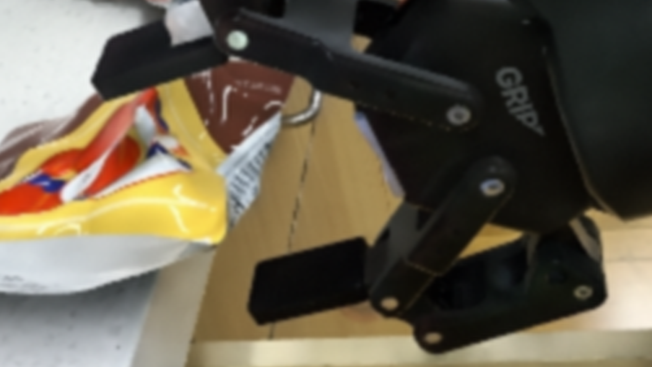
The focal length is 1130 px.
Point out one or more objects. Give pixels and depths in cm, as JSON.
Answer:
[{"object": "snack bag", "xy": [81, 183], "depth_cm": 32.6}]

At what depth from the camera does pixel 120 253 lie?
0.985 feet

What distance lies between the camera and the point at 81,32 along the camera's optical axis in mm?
469

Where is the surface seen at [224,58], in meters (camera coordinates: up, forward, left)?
(0.031, 0.281, 0.025)

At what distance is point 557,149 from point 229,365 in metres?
0.163

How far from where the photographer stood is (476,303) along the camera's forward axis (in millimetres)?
344

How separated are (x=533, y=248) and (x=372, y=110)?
0.232 feet

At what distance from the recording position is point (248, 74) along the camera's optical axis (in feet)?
1.253

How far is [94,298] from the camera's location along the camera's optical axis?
1.135ft

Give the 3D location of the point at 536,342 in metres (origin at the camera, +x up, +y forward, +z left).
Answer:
(-0.053, 0.384, -0.071)

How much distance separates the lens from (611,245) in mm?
1501

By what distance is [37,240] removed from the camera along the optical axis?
0.292 m

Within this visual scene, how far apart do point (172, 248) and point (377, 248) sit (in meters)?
0.069

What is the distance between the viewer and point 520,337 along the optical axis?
0.387 m
